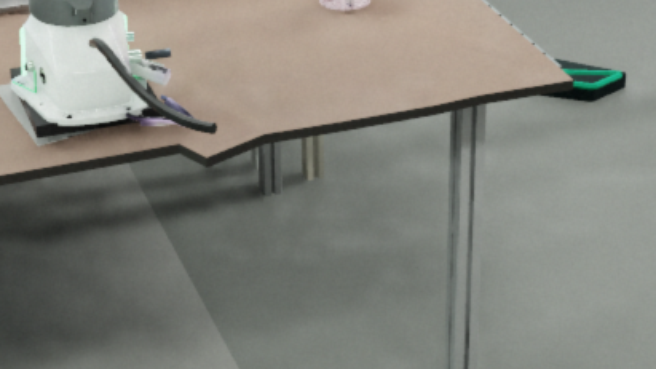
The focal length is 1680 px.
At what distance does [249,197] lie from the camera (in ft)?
11.82

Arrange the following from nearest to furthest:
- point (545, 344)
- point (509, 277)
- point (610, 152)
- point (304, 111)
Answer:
point (304, 111) < point (545, 344) < point (509, 277) < point (610, 152)

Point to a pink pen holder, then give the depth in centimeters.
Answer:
(342, 2), 262.3 centimeters

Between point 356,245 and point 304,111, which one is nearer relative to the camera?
point 304,111

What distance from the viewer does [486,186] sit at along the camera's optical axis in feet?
11.93

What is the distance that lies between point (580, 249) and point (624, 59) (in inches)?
38.50

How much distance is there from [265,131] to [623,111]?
6.262 ft

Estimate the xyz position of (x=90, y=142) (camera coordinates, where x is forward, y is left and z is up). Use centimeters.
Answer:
(219.5, 31.2, 5.5)

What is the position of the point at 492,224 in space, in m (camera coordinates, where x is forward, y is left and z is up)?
(3.484, -0.336, -0.082)

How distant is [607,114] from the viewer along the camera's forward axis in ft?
12.96

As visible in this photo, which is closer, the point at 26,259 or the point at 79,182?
the point at 26,259

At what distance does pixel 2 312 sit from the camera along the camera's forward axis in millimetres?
3193

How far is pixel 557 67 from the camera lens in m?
2.39

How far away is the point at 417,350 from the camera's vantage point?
306.5 cm

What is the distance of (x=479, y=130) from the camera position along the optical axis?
247.4cm

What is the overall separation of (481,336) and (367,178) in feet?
2.19

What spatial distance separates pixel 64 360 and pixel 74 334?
87 millimetres

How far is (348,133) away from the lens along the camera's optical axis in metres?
3.88
